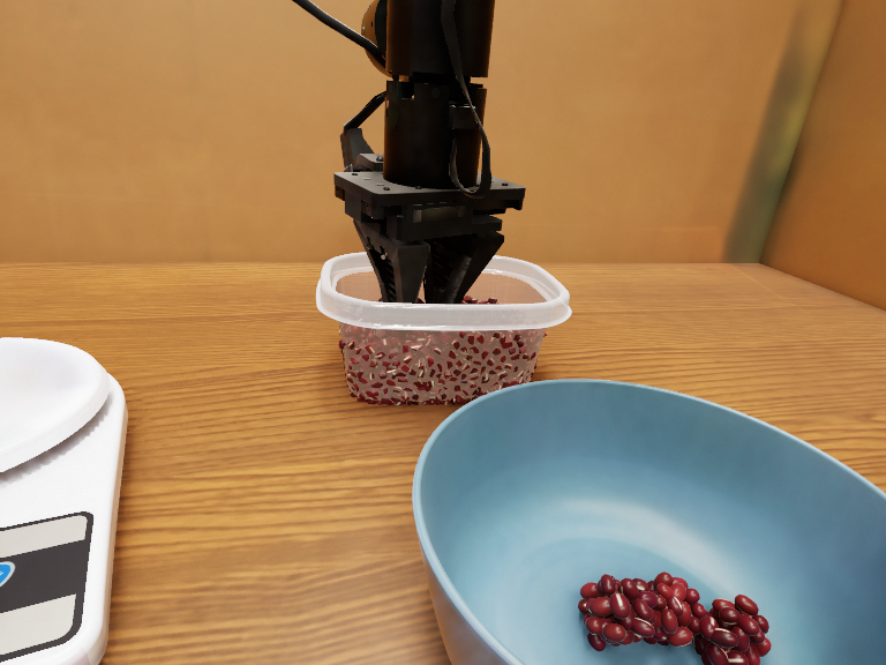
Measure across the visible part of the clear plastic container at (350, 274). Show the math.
Physical size ≈ 12.9 cm
Opposite edges: (339, 325), (545, 330)
Size in pixels = sqrt((545 - 339)^2 + (330 - 325)^2) = 206 px
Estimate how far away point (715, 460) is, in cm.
24.3
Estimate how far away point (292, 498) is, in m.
0.264
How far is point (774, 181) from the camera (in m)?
0.736
